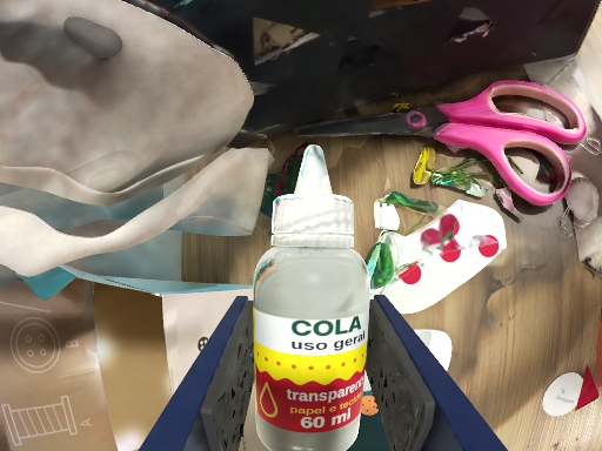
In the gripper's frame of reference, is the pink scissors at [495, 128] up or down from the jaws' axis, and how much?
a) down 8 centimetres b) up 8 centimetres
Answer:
b
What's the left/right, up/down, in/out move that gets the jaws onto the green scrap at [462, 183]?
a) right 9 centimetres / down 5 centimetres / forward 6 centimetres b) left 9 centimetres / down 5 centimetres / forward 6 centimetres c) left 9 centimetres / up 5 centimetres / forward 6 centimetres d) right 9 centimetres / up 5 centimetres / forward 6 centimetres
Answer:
d
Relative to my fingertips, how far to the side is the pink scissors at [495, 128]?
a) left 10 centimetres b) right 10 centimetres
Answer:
b
